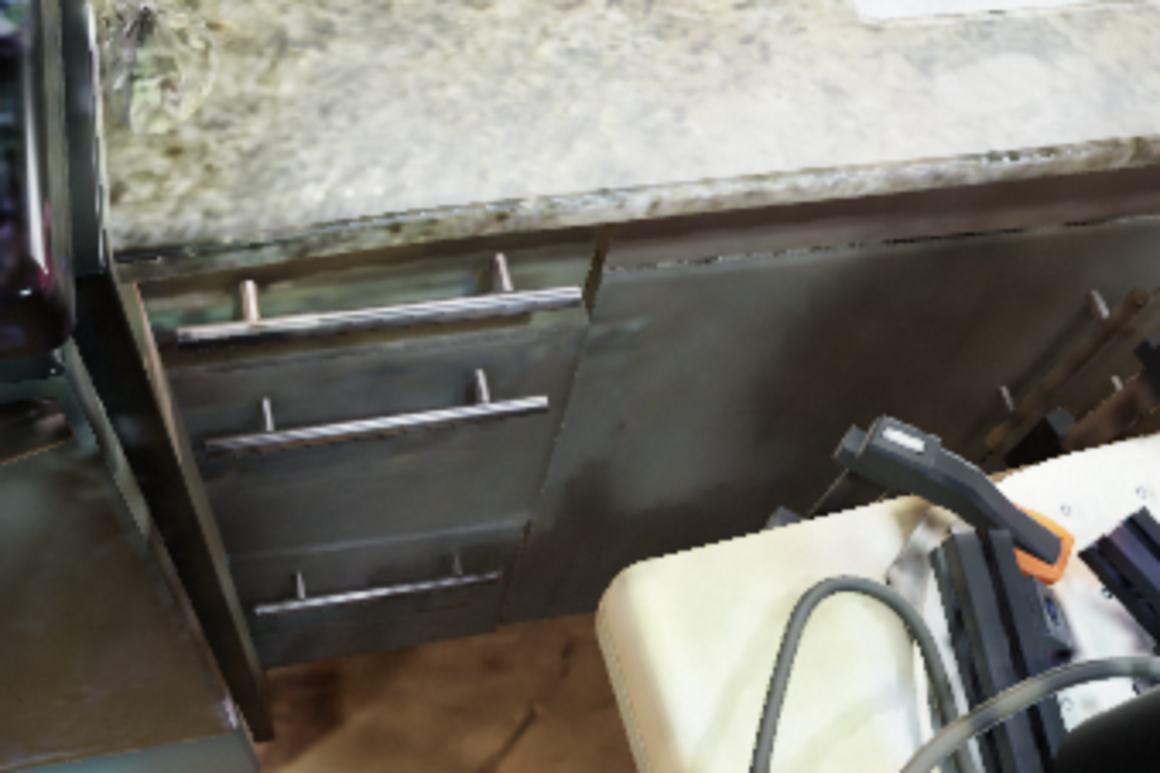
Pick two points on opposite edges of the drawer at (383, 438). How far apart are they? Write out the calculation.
Real span ≈ 24.2 cm
Edge pixels: (198, 469), (567, 409)
Span in the image = √((567 − 198)² + (469 − 409)²) = 374 px
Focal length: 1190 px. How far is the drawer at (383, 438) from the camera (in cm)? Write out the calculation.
Distance = focal length × real span ÷ span in the image = 1190 × 24.2 ÷ 374 = 77.0 cm
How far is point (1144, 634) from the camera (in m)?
0.511
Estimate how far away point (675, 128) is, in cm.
56.7
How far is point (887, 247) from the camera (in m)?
0.690
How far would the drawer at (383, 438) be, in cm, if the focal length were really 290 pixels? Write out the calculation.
Distance = focal length × real span ÷ span in the image = 290 × 24.2 ÷ 374 = 18.8 cm
